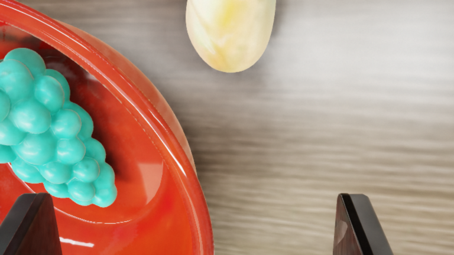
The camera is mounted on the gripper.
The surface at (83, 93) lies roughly 4.2 in from the fingertips.
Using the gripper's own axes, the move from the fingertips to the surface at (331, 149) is 1.9 in to the right, 0.8 in down and 2.6 in forward.
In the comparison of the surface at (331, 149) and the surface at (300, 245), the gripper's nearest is the surface at (331, 149).
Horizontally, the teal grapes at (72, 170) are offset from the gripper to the left.
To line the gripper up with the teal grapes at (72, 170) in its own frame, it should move 2.1 in to the left and 1.3 in down.
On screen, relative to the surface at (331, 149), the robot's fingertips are lower.
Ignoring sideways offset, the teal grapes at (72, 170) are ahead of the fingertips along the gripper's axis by 2.8 in.
